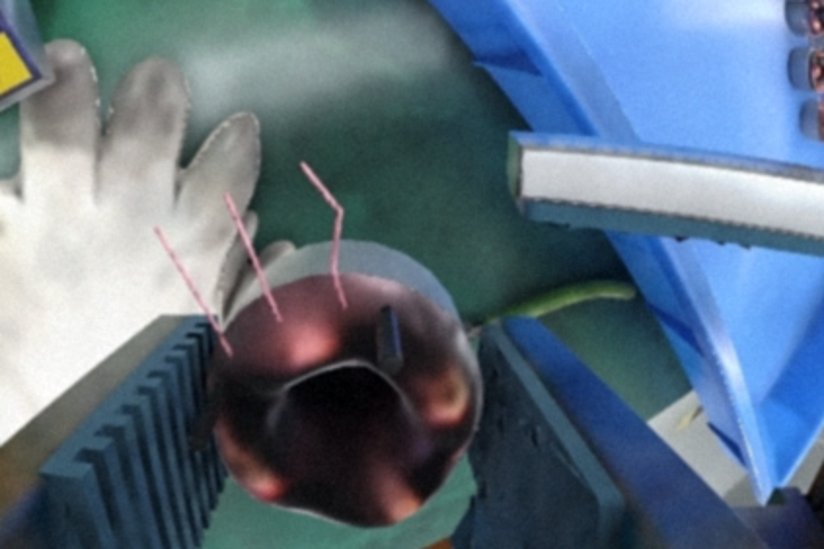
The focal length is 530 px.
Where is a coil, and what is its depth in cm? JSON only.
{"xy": [373, 413], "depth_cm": 7.6}
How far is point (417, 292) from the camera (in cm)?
6.1
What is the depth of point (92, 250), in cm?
17.1
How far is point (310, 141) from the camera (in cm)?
19.9
